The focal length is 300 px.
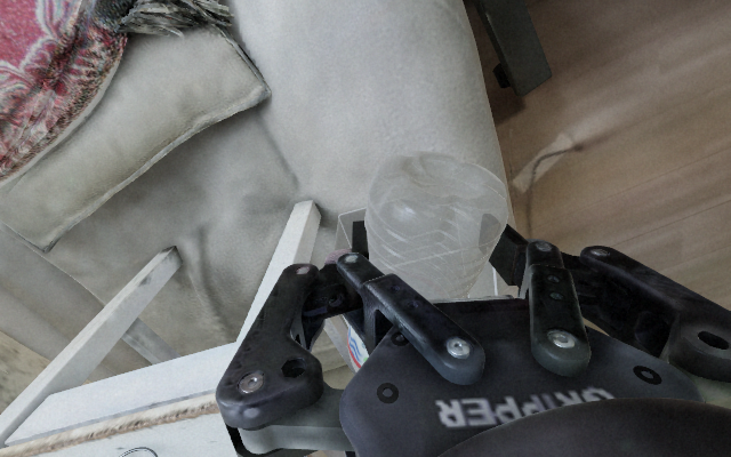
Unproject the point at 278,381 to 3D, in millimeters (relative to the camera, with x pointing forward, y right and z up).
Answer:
(71, -20, -36)

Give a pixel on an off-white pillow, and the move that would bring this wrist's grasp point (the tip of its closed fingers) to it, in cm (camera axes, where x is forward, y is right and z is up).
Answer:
[151,80], offset (10.6, -22.8, 13.6)

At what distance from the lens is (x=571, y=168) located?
2.761ft

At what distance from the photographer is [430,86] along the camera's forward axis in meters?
0.314

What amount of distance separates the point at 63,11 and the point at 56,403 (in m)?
0.306

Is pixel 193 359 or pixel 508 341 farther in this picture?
pixel 193 359

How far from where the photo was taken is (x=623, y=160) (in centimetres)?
83.9

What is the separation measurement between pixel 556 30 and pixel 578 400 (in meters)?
0.867

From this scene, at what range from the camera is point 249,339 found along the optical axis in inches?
3.28

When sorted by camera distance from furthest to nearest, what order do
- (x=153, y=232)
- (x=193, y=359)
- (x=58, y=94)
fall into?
(x=153, y=232) → (x=58, y=94) → (x=193, y=359)

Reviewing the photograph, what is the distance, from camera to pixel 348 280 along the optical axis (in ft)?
0.364

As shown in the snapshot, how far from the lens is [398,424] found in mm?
63

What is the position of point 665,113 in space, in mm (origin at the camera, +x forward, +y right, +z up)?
(783, 774, 296)

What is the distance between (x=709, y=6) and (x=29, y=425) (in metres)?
1.293

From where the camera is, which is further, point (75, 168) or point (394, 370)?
point (75, 168)

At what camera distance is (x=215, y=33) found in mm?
282

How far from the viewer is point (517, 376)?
0.072 m

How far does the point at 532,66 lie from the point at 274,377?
74.0cm
